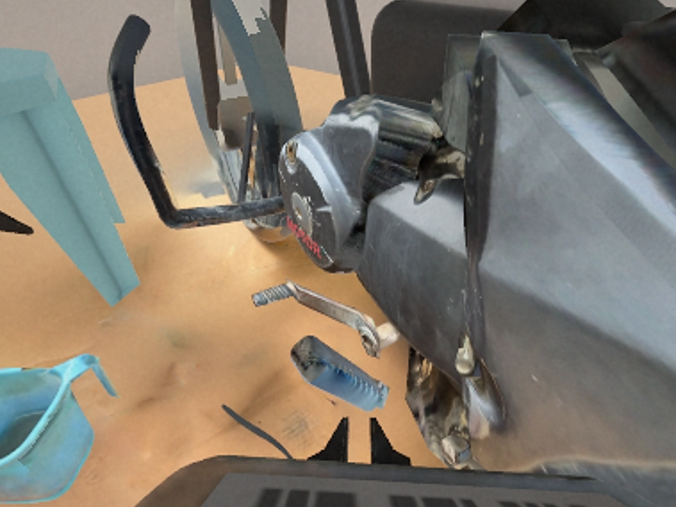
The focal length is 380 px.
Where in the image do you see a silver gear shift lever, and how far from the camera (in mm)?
[375,338], 327 mm

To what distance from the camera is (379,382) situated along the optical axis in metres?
0.313

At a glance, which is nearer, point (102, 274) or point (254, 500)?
point (254, 500)

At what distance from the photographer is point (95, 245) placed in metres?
0.798

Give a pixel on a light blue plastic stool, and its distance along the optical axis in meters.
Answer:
[75,206], 0.750 meters

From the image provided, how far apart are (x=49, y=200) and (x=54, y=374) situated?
0.322m

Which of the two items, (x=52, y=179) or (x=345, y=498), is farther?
(x=52, y=179)

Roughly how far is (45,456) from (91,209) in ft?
1.461

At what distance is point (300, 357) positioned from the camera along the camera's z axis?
0.236 metres

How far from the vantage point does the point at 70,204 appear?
29.09 inches

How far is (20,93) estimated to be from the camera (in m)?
0.620

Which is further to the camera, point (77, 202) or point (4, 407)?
point (77, 202)

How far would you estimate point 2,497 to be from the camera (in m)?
0.524

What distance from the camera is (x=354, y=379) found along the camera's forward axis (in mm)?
259

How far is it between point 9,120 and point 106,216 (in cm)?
21.8

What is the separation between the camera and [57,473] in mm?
531

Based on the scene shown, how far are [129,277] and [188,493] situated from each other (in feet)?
3.146

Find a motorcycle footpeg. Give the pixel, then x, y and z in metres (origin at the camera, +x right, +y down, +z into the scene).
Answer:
(345, 384), at (0.006, 0.087, 0.252)

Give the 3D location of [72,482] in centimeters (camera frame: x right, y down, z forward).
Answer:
(-37.1, 32.2, 56.2)

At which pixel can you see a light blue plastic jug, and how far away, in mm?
[41,452], 499 mm

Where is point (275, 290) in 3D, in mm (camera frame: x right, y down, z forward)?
(-64, 38, 407)
